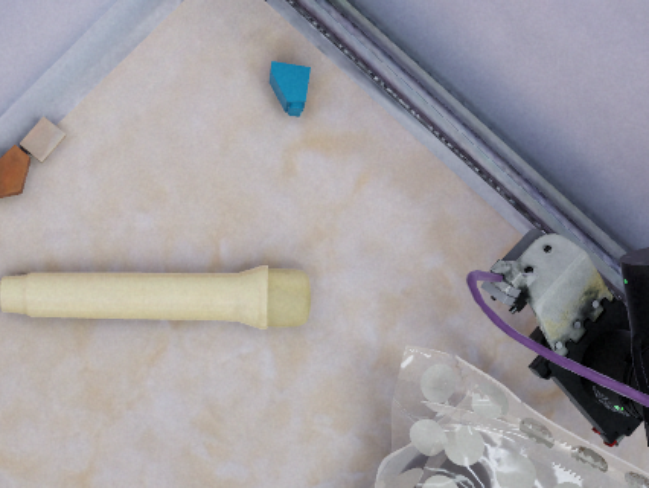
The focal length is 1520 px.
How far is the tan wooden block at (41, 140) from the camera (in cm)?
124.0
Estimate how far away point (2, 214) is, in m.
1.209
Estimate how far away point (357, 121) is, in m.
1.235
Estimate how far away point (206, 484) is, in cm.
117.7
